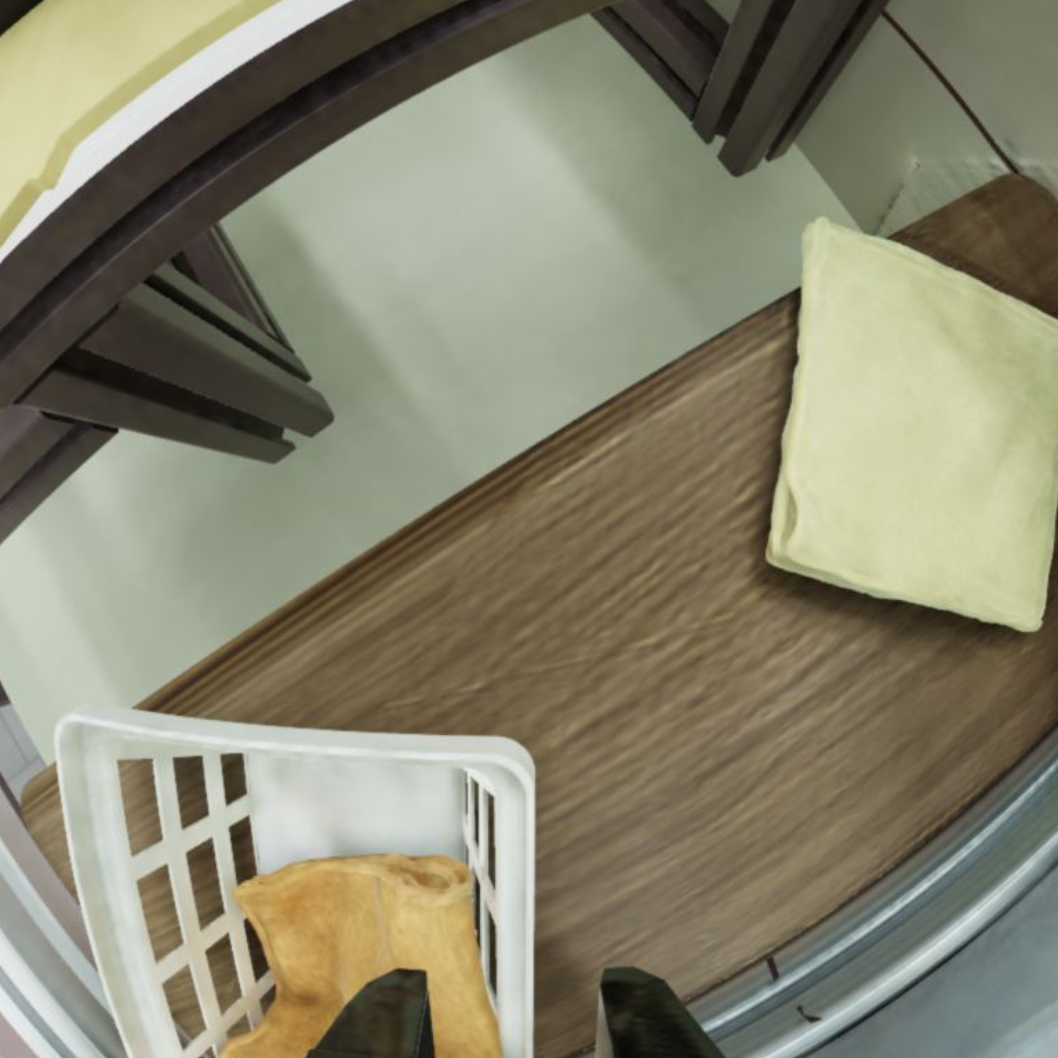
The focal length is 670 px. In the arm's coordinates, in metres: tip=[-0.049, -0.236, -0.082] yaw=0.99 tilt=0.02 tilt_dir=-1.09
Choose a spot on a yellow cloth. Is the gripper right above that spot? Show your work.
Yellow cloth: at (865, 482)
Going straight down, the gripper lands at: (521, 980)
Offset right in the picture ≈ 0.091 m
Offset up in the picture ≈ 0.109 m
Picture right, in the arm's axes = (cos(yaw), sin(yaw)) = (cos(0.99), sin(0.99)) = (0.549, 0.836)
Picture up, in the arm's axes = (-sin(yaw), cos(yaw)) = (-0.836, 0.549)
Move = offset right * picture right + offset up * picture up = 0.091 * (0.549, 0.836) + 0.109 * (-0.836, 0.549) = (-0.041, 0.136) m
Target = tip + move = (-0.049, -0.236) + (-0.041, 0.136) = (-0.090, -0.100) m
Distance to move = sqrt((-0.041)^2 + 0.136^2) = 0.142 m
Lined up (within 0.02 m)? 0.142 >= 0.02, so no
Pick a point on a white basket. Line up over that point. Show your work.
White basket: at (302, 780)
Going straight down, the gripper lands at: (521, 980)
Offset right in the picture ≈ -0.063 m
Offset up in the picture ≈ 0.025 m
Picture right, in the arm's axes = (cos(yaw), sin(yaw)) = (cos(0.99), sin(0.99)) = (0.549, 0.836)
Picture up, in the arm's axes = (-sin(yaw), cos(yaw)) = (-0.836, 0.549)
Move = offset right * picture right + offset up * picture up = -0.063 * (0.549, 0.836) + 0.025 * (-0.836, 0.549) = (-0.055, -0.039) m
Target = tip + move = (-0.049, -0.236) + (-0.055, -0.039) = (-0.104, -0.275) m
Distance to move = sqrt((-0.055)^2 + (-0.039)^2) = 0.067 m
Lined up to begin with (within 0.02 m)? 0.067 >= 0.02, so no
